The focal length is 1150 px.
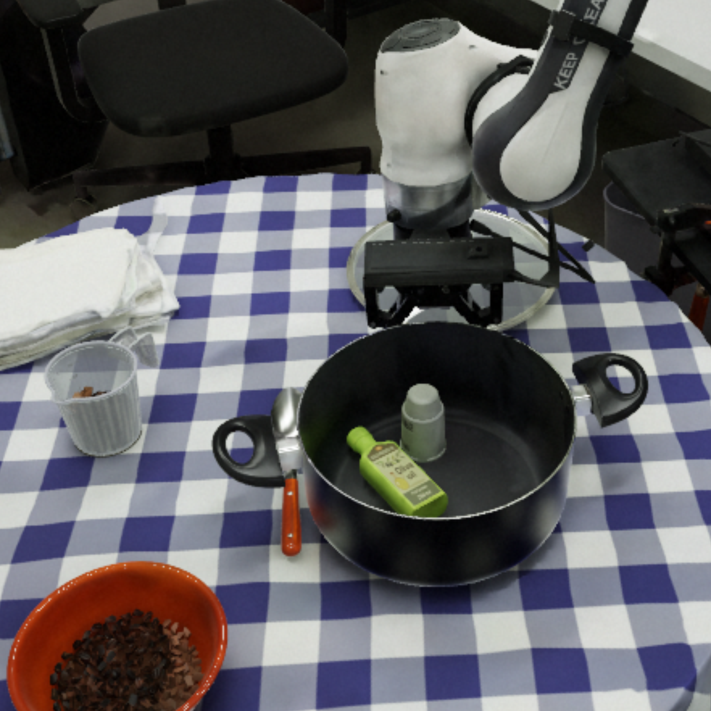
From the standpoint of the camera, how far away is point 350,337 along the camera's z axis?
1255mm

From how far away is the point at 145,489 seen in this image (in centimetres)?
110.6

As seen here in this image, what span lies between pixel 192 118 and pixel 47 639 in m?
1.398

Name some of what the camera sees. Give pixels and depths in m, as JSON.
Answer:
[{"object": "black pot", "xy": [505, 386], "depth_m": 1.119}, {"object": "red bowl", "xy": [52, 621], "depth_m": 0.950}, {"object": "clear measuring cup", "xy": [99, 437], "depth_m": 1.116}, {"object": "green bottle", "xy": [411, 498], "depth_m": 1.036}]

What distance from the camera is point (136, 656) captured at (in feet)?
3.131

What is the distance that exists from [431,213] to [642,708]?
45.5 cm

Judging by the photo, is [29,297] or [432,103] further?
[29,297]

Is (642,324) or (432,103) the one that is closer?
(432,103)

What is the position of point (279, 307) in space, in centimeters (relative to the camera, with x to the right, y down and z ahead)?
(-8.4, -5.4, 129.9)

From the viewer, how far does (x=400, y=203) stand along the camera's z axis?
1.045m

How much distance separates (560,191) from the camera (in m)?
0.932

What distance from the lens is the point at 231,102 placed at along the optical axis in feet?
7.198

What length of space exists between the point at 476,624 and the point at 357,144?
6.912ft

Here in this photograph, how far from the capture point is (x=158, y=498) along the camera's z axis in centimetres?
109.6

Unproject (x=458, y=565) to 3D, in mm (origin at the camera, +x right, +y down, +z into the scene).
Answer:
(86, 173, 961)

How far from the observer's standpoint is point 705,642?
0.946 metres

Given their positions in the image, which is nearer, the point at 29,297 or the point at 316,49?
the point at 29,297

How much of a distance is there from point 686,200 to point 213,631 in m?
0.819
